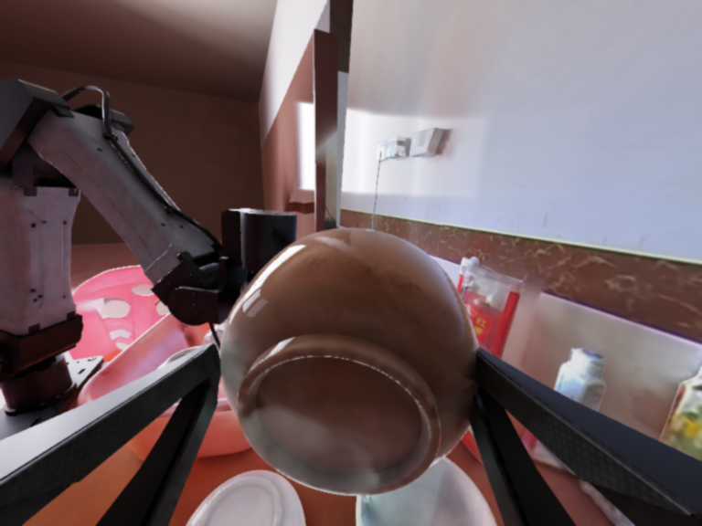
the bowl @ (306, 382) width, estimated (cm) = 9
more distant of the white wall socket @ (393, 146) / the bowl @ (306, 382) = white wall socket
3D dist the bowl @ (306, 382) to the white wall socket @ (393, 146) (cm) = 84
